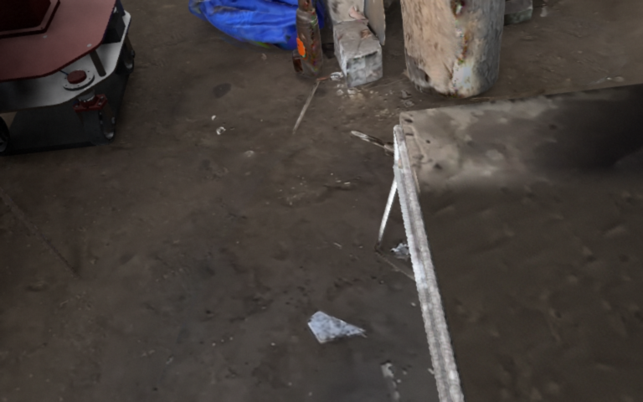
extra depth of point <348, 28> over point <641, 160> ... 1.08 m
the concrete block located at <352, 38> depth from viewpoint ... 1.80 m
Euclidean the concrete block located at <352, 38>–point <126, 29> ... 0.68 m
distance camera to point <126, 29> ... 1.75 m
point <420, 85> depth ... 1.75 m
